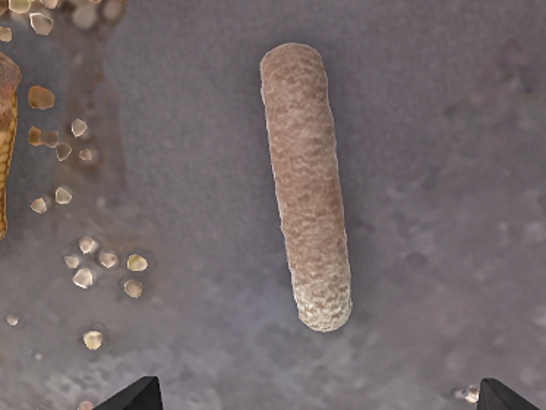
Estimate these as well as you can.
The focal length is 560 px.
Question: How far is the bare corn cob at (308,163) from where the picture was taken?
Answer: 207 mm

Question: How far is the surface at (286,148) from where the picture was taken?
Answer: 208 mm

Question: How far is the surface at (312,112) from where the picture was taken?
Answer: 205 mm

